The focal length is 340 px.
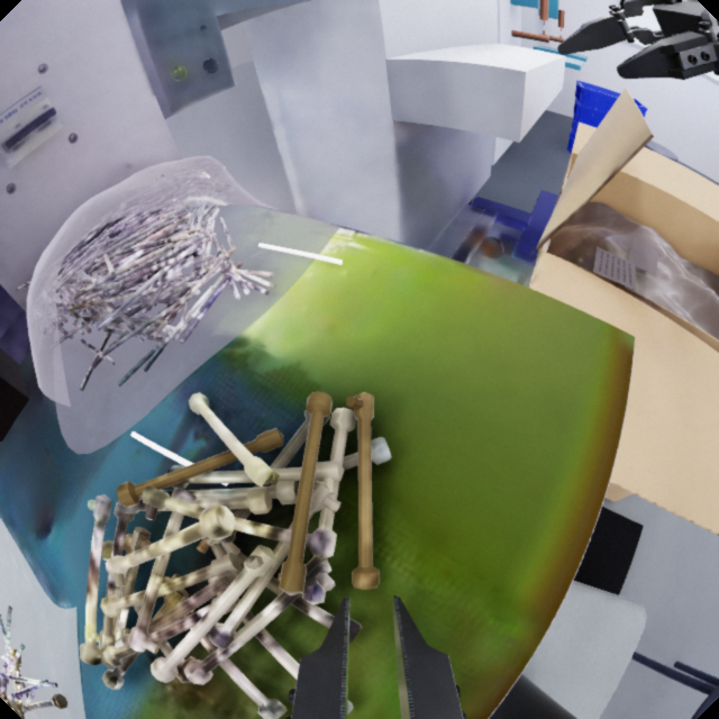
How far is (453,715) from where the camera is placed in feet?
0.159

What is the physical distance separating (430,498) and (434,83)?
702 millimetres

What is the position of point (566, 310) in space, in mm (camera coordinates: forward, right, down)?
(184, 129, -30)

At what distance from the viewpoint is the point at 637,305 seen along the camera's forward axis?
1.095 ft

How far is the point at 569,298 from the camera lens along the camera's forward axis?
1.161 feet

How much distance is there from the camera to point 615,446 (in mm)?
134

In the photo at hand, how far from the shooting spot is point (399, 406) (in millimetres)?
165

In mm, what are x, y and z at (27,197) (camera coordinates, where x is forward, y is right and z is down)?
(186, -317, -155)

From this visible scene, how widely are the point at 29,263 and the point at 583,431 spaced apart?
0.469 meters

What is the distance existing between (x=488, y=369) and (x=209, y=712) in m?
0.227

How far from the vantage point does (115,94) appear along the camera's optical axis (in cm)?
20.7

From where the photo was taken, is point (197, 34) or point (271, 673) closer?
point (271, 673)

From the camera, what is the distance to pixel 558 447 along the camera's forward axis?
0.140 m

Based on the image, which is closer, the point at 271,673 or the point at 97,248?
the point at 271,673

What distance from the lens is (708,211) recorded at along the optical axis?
44.4 centimetres

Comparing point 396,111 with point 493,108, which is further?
point 396,111

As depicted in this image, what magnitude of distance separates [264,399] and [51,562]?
193 millimetres

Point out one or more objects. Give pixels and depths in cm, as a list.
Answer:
- brown knobbed rod (360,406): 14.1 cm
- cream rod (253,566): 9.8 cm
